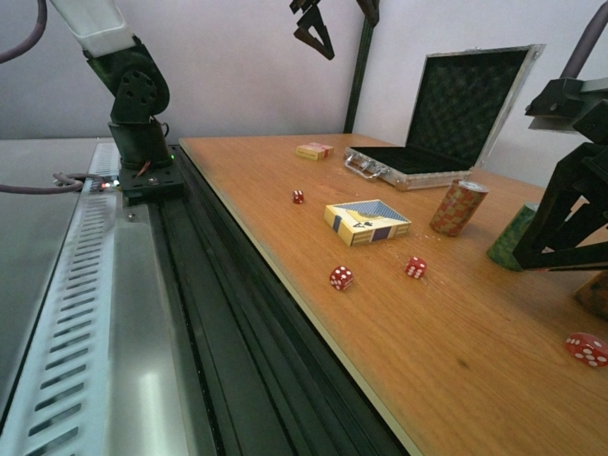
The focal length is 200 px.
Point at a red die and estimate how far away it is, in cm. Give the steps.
Pixel: (591, 351)
Endpoints: (581, 362), (594, 336)
Apparent span = sqrt((594 - 581)**2 + (362 - 336)**2) = 29 px
Actual span ~ 2.2 cm
Distance from the camera = focal length * actual span / apparent span = 200 * 2.2 / 29 = 15.2 cm
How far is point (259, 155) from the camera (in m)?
0.49
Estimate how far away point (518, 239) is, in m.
0.22
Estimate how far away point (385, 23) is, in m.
0.70
